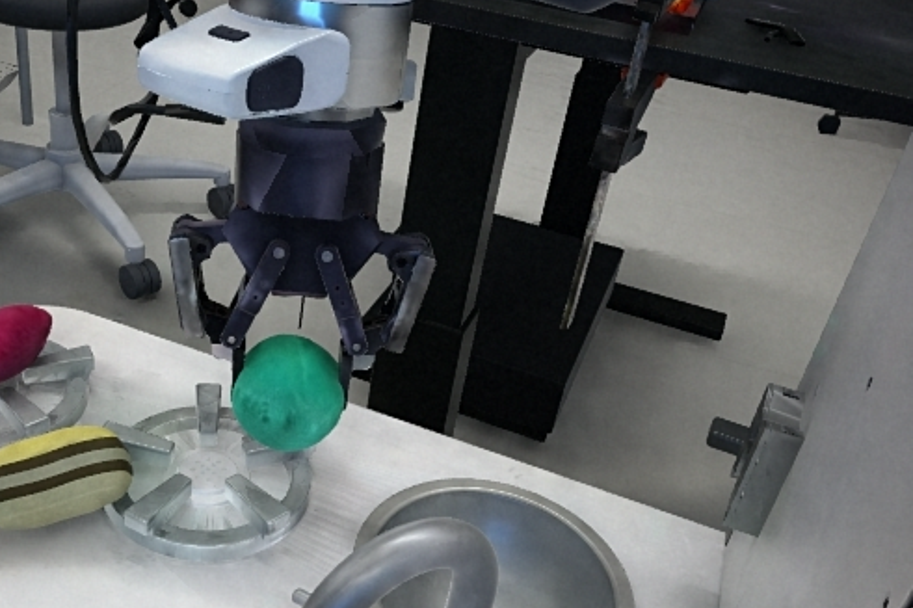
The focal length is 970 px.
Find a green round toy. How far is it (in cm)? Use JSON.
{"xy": [294, 396], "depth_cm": 52.7}
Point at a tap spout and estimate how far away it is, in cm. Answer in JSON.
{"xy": [473, 597], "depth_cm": 40.0}
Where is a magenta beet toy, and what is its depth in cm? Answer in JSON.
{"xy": [26, 326], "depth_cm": 63.5}
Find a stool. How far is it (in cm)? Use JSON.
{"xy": [43, 2], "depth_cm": 146.1}
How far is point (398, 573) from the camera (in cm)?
35.6
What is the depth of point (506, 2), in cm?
67.9
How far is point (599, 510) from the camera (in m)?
0.628
